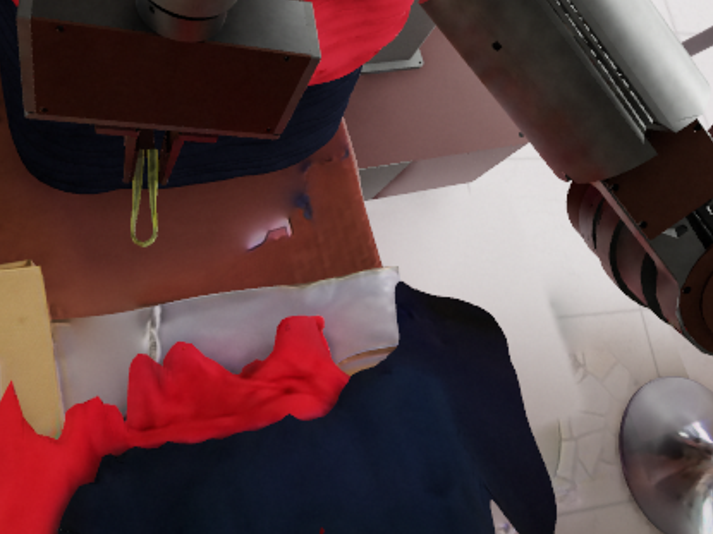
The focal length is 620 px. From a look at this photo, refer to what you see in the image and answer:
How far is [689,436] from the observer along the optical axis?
1591 millimetres

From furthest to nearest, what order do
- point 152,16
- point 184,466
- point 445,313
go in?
point 445,313, point 184,466, point 152,16

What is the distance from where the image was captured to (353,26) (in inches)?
22.16

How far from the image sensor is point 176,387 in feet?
2.115

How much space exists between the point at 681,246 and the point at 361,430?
407mm

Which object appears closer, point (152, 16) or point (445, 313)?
point (152, 16)

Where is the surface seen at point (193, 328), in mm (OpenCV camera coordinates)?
(-179, 65, 676)

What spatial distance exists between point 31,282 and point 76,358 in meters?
0.105

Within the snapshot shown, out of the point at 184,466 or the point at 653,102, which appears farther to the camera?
the point at 184,466

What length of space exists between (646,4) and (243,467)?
1.656ft

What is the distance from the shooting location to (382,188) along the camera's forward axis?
136.7 cm

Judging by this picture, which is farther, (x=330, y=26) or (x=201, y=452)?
(x=201, y=452)

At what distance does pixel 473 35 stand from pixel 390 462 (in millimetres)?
470

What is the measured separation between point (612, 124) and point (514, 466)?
1.838 feet

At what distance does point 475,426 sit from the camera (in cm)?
70.6

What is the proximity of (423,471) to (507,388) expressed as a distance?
0.522 feet

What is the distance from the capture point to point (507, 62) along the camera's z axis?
0.241m

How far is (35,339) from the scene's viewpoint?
0.565 metres

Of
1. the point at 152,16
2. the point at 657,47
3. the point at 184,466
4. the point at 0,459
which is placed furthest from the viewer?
the point at 184,466

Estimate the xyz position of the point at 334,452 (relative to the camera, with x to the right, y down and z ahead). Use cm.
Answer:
(-2.3, 17.3, 61.8)

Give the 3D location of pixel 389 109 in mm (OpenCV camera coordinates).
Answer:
(65, -323, 1228)

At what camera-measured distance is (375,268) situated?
75.9 cm

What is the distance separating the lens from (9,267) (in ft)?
1.876
